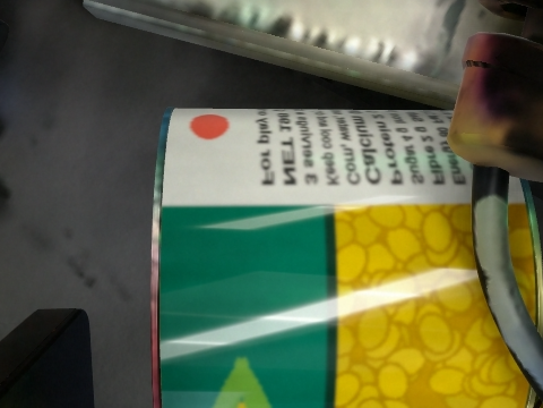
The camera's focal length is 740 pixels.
Before grasping the spot at pixel (92, 200), what lateral and vertical alignment move is needed?
5 centimetres left, then 1 centimetre up

how far till the fingertips are even with the spot at pixel (31, 270)
5 centimetres

Lateral offset, tool tip to the spot at pixel (31, 270)?
7 centimetres left

What is the projected distance from the fingertips to the spot at pixel (92, 200) along the approach direction?
5 centimetres

